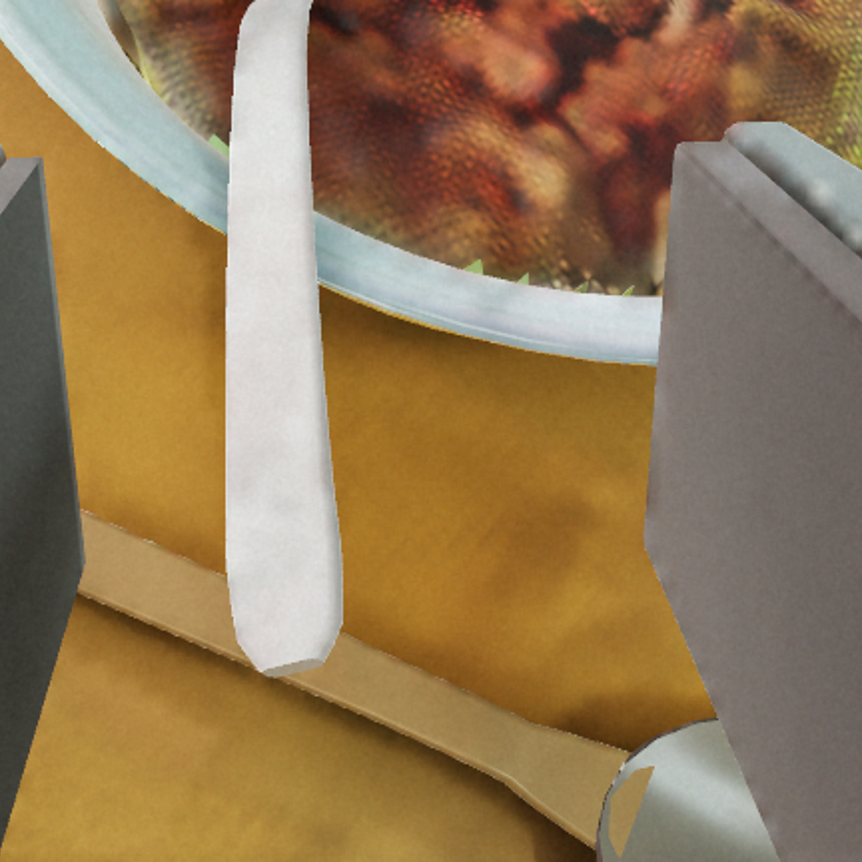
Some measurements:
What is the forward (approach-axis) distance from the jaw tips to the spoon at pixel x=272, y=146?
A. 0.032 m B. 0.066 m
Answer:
B.
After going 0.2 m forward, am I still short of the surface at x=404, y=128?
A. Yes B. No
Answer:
B.
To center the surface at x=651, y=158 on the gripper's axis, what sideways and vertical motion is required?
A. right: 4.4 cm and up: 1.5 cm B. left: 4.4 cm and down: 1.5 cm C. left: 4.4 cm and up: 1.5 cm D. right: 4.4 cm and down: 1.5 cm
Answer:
D.
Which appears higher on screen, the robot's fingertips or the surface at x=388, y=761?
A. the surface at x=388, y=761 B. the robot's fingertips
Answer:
B.
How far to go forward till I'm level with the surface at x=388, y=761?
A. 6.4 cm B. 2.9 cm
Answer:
A.
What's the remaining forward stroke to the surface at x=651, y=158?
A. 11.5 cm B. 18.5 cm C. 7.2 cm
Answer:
A.
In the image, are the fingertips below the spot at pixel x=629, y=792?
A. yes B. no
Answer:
B.
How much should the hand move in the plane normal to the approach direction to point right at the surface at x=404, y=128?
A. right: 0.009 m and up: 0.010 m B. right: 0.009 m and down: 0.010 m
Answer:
B.
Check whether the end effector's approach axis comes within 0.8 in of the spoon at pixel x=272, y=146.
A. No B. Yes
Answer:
B.
